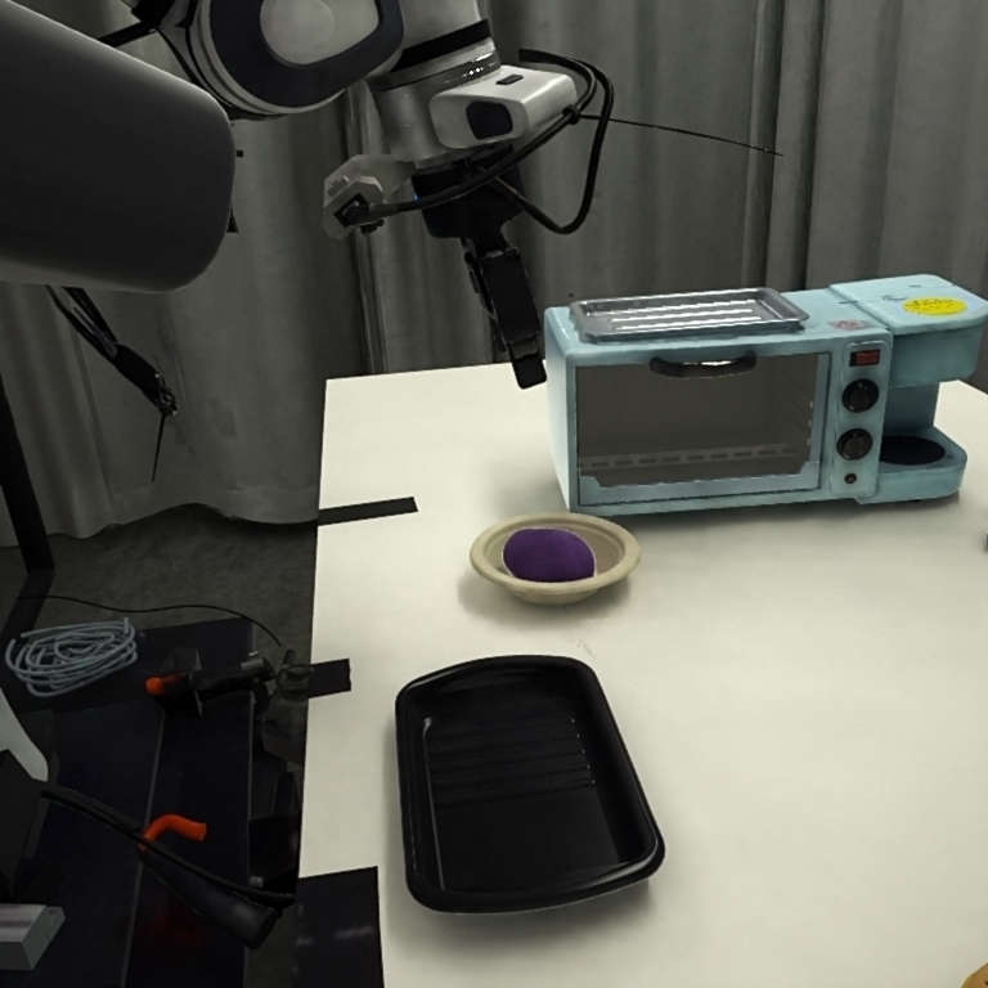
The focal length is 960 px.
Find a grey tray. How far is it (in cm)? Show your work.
Location: (742, 306)
Endpoints: (577, 323), (798, 306)
Span in the image = √((798 - 577)² + (323 - 306)²) = 222 px
True span ≈ 22.6 cm
Depth = focal length × true span / span in the image = 960 × 22.6 / 222 = 97.7 cm
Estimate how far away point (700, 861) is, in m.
0.59
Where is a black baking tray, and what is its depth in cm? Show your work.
Location: (570, 798)
Endpoints: (400, 795), (635, 771)
Span in the image = √((635 - 400)² + (795 - 771)²) = 236 px
True span ≈ 15.3 cm
Depth = focal length × true span / span in the image = 960 × 15.3 / 236 = 62.2 cm
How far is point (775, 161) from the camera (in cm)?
227.7
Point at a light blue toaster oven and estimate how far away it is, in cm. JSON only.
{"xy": [710, 435], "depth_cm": 95.4}
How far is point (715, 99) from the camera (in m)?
2.42
